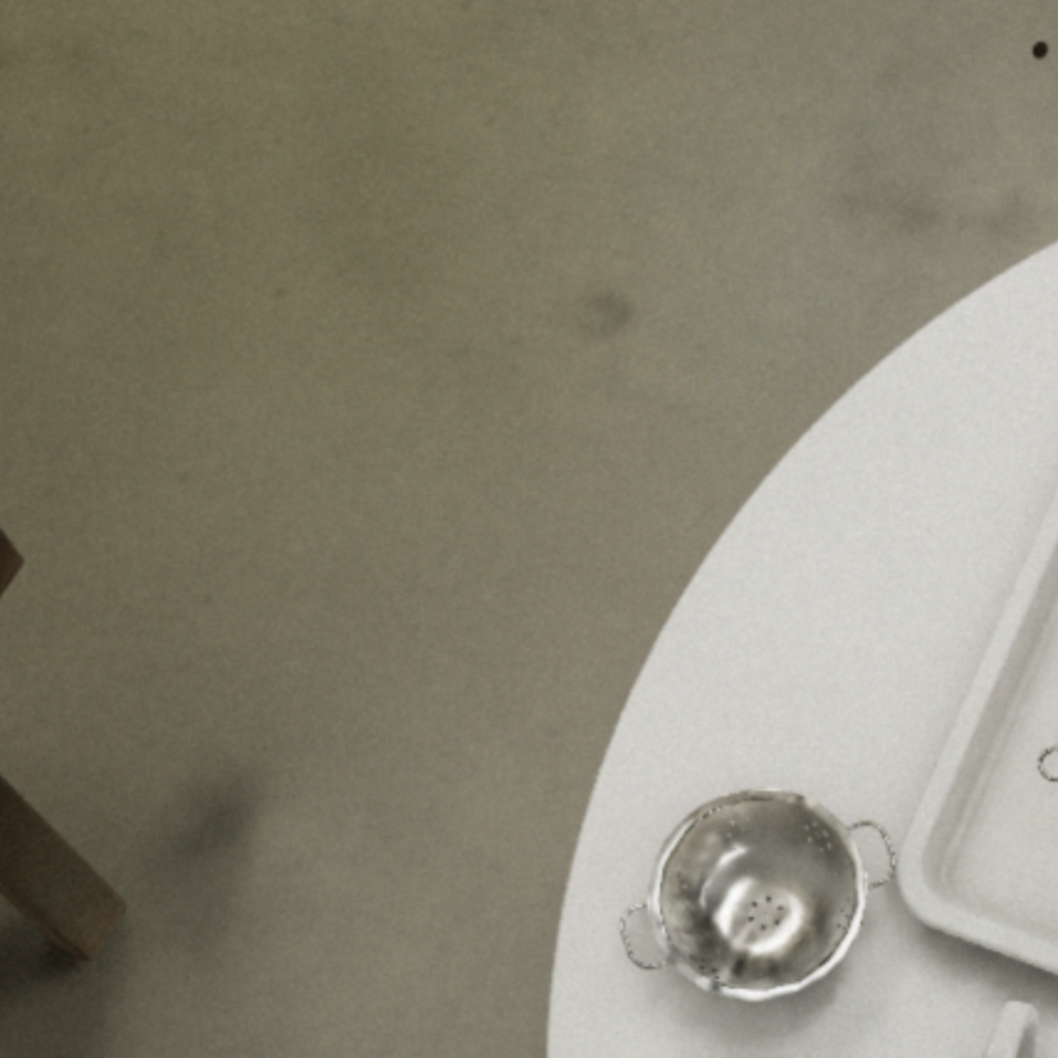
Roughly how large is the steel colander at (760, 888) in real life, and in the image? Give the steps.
Real size ≈ 10.0 cm
Endpoints: (704, 988), (810, 801)
Apparent size = √((810 - 704)² + (988 - 801)²) = 215 px
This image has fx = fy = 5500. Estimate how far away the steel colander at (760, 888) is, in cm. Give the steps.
Depth = focal length × real size / apparent size = 5500 × 10.0 / 215 = 255.8 cm
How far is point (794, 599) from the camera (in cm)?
262.5
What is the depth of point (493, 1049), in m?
3.292
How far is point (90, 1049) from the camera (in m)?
3.305
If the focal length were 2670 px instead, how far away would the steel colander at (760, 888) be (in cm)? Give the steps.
Depth = focal length × real size / apparent size = 2670 × 10.0 / 215 = 124.2 cm
